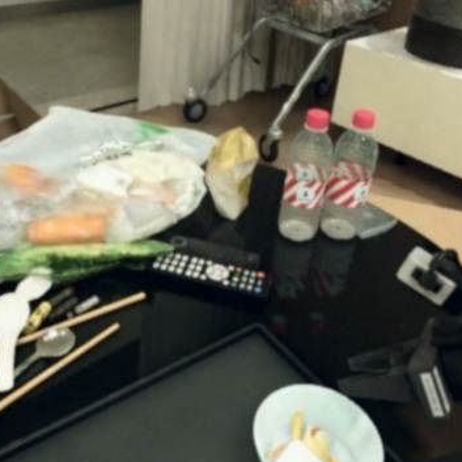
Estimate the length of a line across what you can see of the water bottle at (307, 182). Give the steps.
Actual size ≈ 5.9 cm
Endpoints: (285, 179), (325, 186)
Size in pixels = √((325 − 285)² + (186 − 179)²) = 41 px
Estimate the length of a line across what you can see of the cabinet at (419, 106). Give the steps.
Actual size ≈ 29.4 cm
Endpoints: (405, 152), (432, 68)
Size in pixels = √((432 − 405)² + (152 − 68)²) = 88 px
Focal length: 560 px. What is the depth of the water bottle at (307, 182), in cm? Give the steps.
Distance = focal length × actual size / size in pixels = 560 × 5.9 / 41 = 80.6 cm
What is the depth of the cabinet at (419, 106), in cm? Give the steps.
Distance = focal length × actual size / size in pixels = 560 × 29.4 / 88 = 187.1 cm
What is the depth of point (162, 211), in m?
0.774
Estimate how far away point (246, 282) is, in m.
0.751
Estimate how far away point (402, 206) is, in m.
1.644
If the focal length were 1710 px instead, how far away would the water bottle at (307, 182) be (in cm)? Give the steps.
Distance = focal length × actual size / size in pixels = 1710 × 5.9 / 41 = 246.1 cm
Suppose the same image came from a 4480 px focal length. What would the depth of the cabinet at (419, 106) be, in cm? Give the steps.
Distance = focal length × actual size / size in pixels = 4480 × 29.4 / 88 = 1496.7 cm
